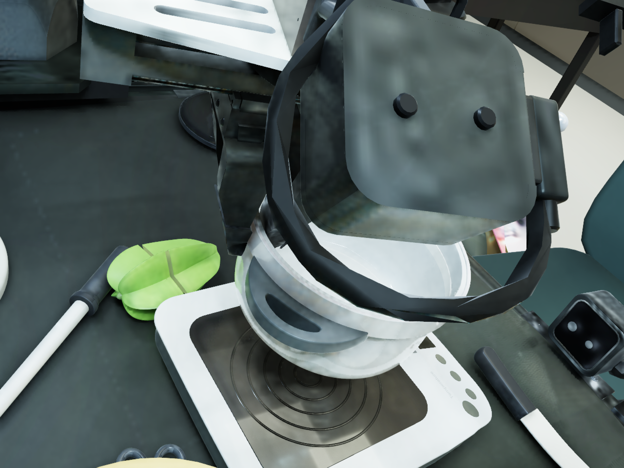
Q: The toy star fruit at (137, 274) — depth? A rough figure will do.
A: 14 inches
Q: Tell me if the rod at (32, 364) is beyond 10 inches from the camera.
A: Yes
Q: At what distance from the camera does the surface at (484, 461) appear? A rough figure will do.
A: 15 inches
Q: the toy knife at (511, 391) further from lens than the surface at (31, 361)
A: Yes
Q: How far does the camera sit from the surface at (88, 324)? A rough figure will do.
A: 14 inches
